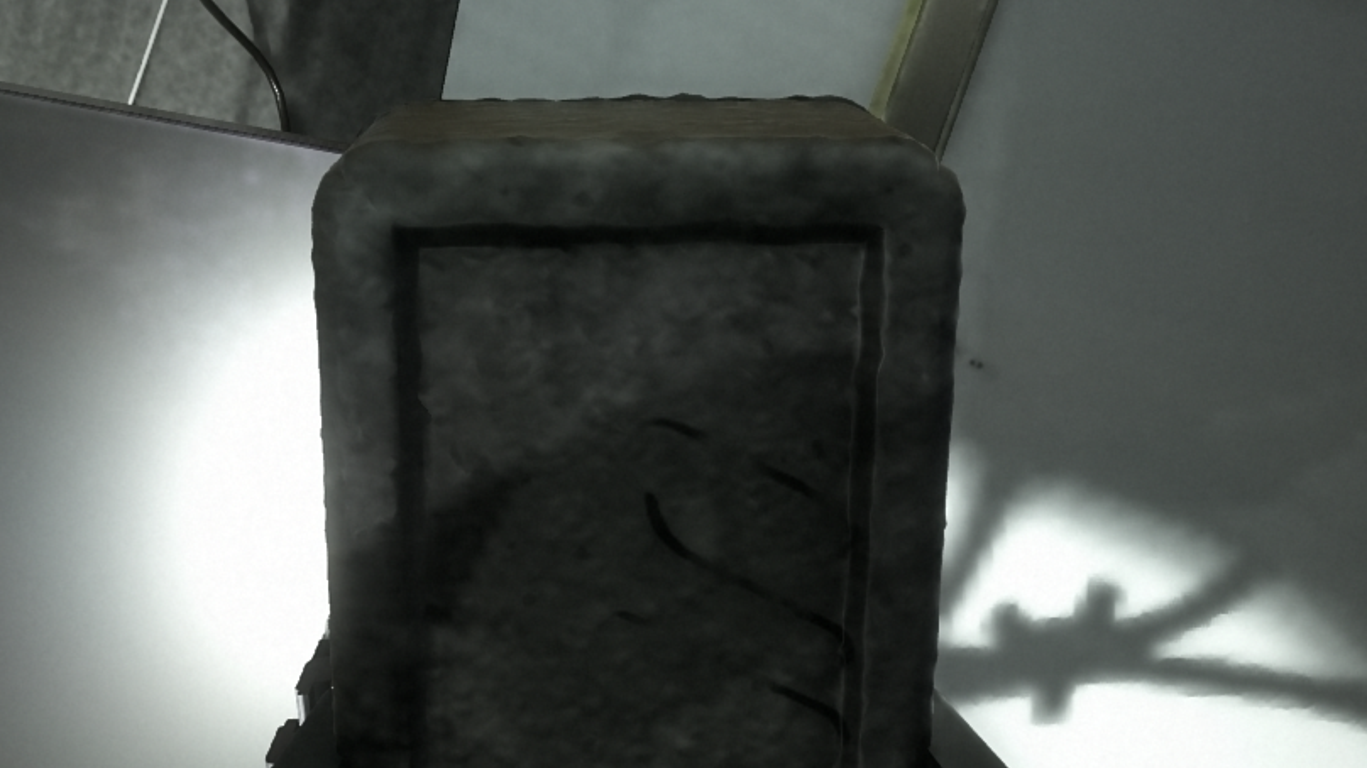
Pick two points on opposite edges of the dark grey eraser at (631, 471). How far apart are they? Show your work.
Real size: about 4.9 cm
Edge pixels: (323, 471), (947, 471)
Size in the image = 947 - 323 = 624 px
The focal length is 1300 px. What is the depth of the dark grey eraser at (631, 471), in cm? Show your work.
Distance = focal length * real size / size in the image = 1300 * 4.9 / 624 = 10.2 cm
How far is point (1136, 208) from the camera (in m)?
0.210
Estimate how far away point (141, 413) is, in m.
0.261
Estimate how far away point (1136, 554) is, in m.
0.217
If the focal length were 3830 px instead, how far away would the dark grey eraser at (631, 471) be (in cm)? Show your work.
Distance = focal length * real size / size in the image = 3830 * 4.9 / 624 = 30.1 cm
